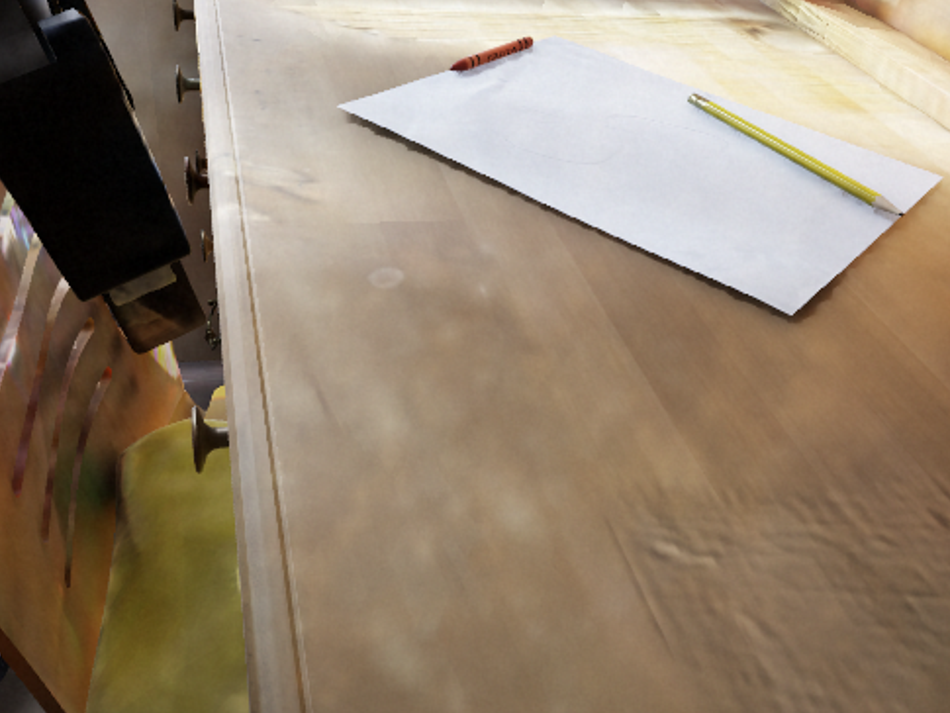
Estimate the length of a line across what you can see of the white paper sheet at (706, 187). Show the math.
True size ≈ 27.9 cm
Edge pixels: (415, 81), (867, 246)
Apparent size = √((867 − 415)² + (246 − 81)²) = 481 px
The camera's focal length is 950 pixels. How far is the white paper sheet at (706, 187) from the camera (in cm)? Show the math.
Distance from the camera = focal length × true size / apparent size = 950 × 27.9 / 481 = 55.1 cm
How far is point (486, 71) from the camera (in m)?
0.60
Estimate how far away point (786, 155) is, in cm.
54.0
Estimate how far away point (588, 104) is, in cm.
57.9
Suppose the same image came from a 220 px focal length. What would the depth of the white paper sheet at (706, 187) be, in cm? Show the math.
Distance from the camera = focal length × true size / apparent size = 220 × 27.9 / 481 = 12.8 cm
